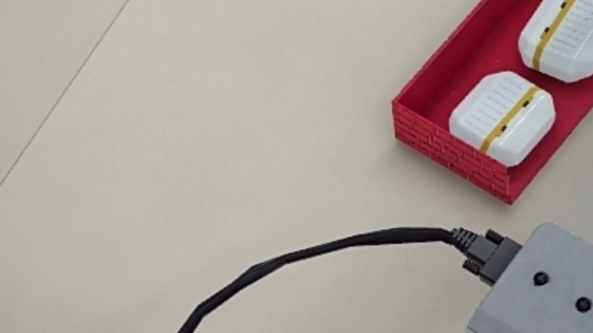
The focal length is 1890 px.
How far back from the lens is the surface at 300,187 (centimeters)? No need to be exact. It's about 98 cm away.
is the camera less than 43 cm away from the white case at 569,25 no
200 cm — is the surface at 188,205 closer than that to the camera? yes
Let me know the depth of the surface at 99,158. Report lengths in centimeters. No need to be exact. Depth: 101 cm.
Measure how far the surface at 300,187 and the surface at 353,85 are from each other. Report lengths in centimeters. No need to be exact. My estimate is 7 cm.
